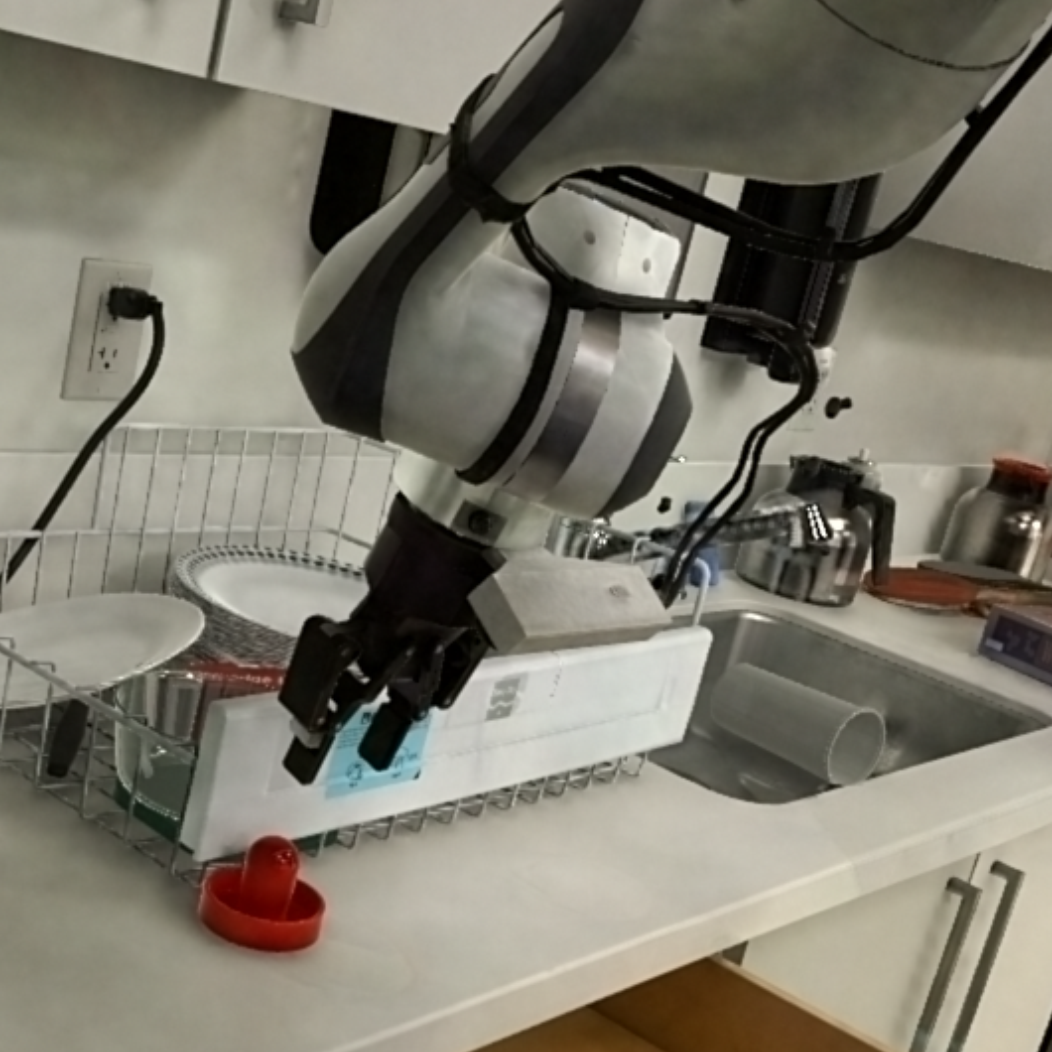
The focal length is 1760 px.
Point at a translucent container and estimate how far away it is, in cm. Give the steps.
Position in the image: (848, 731)
Edges: (710, 695), (878, 756)
Size in the image = √((878 - 710)² + (756 - 695)²) = 179 px
Real size ≈ 21.3 cm
Distance from the camera = focal length × real size / size in the image = 1760 × 21.3 / 179 = 209.4 cm
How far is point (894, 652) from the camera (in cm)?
215.9
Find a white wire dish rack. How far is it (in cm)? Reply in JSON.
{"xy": [471, 743], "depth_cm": 122.7}
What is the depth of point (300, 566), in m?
1.607
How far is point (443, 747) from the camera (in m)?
1.203
